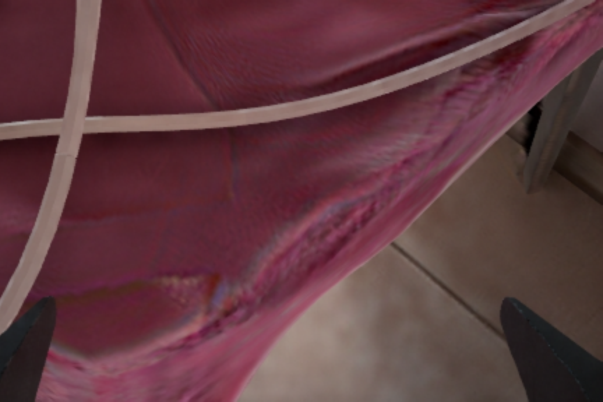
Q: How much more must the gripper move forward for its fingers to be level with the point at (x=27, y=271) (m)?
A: 0.024
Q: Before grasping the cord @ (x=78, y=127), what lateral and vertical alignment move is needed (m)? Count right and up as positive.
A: -0.056, 0.017
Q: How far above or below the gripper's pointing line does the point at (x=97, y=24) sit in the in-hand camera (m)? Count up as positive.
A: 0.041
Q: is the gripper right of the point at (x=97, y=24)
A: Yes
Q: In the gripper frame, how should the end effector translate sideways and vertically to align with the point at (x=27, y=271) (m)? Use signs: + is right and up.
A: -0.069, -0.016
